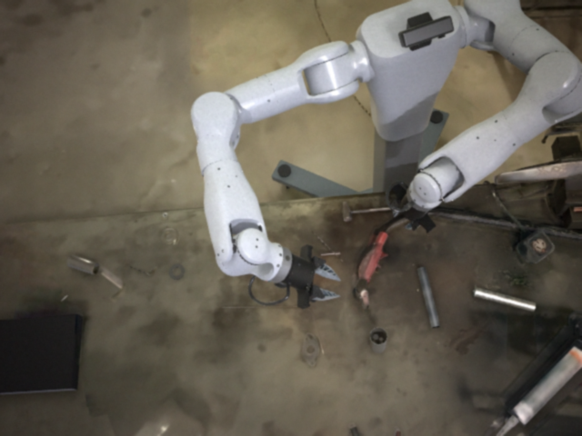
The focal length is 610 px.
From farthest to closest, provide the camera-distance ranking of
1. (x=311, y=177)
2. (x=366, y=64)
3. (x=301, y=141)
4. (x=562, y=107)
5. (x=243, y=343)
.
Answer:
(x=301, y=141) > (x=311, y=177) > (x=243, y=343) > (x=366, y=64) > (x=562, y=107)

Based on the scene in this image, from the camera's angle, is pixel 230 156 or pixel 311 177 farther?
pixel 311 177

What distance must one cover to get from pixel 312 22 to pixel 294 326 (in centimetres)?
185.3

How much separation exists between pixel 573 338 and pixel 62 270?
1370mm

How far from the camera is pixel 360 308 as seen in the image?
5.243 feet

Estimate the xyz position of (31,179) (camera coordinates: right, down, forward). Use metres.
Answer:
(-1.210, -0.180, 2.856)

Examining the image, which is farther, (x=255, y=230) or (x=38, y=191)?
(x=38, y=191)

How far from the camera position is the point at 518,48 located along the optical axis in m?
1.27

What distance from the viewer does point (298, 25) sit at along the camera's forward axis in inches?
117.34

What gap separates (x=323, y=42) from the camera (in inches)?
115.34

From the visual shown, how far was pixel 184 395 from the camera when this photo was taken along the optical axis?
1.57 m

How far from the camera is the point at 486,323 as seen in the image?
1547 millimetres

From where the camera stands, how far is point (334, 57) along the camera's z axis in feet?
4.41

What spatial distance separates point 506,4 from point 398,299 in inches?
29.47

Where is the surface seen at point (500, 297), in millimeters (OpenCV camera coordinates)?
(527, 200, 1540)

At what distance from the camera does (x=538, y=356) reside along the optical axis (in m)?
1.50

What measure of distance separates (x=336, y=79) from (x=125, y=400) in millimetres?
966
